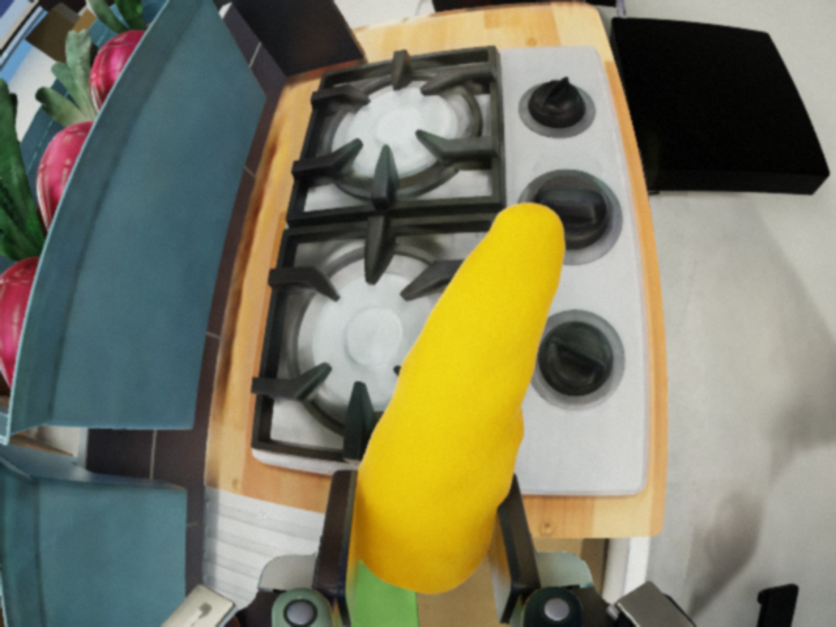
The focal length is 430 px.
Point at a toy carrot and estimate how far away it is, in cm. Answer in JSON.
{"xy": [448, 469], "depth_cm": 8.8}
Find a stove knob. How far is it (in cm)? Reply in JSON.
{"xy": [578, 350], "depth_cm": 18.4}
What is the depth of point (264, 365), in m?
0.237
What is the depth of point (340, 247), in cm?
25.8
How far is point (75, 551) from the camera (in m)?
0.122
